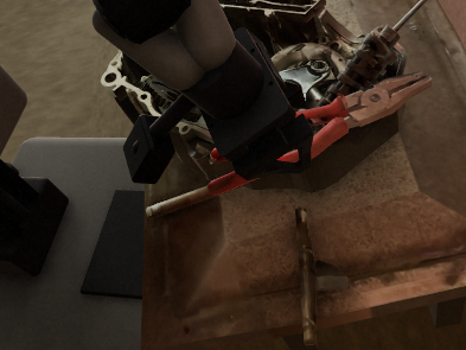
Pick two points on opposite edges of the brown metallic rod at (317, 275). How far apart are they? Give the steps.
Real size ~ 4.1 cm
Edge pixels: (300, 276), (343, 274)
Apparent size = sqrt((343 - 300)**2 + (276 - 274)**2) = 43 px
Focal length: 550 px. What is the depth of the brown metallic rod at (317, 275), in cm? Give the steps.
Depth = focal length * real size / apparent size = 550 * 4.1 / 43 = 52.4 cm
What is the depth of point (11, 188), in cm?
91.9
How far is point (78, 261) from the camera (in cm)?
96.8
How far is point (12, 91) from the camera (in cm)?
73.9
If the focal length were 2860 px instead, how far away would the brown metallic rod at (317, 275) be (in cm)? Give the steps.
Depth = focal length * real size / apparent size = 2860 * 4.1 / 43 = 272.7 cm
